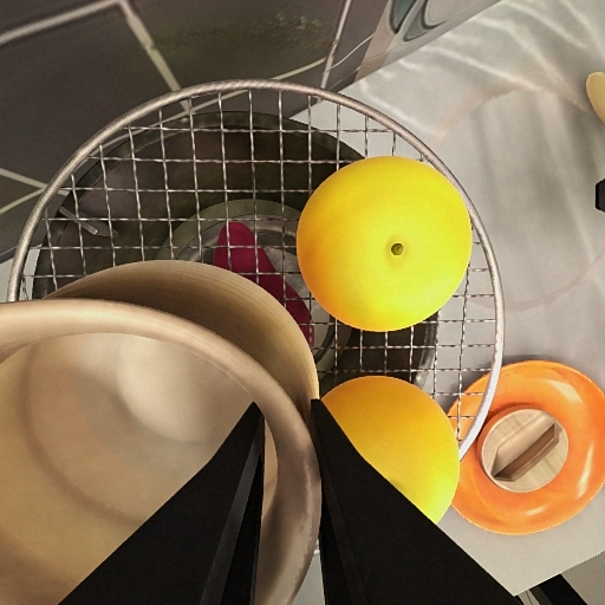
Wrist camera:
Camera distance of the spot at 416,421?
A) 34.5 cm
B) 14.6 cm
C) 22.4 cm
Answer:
B
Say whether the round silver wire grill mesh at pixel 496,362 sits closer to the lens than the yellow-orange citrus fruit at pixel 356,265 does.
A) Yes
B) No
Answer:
B
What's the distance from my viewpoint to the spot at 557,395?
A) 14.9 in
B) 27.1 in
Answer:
A
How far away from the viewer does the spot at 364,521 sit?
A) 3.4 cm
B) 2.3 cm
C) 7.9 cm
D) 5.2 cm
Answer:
D
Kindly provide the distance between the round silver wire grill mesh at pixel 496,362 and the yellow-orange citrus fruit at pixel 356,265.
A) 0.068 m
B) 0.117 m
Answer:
B
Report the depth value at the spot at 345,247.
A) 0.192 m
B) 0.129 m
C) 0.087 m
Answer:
B
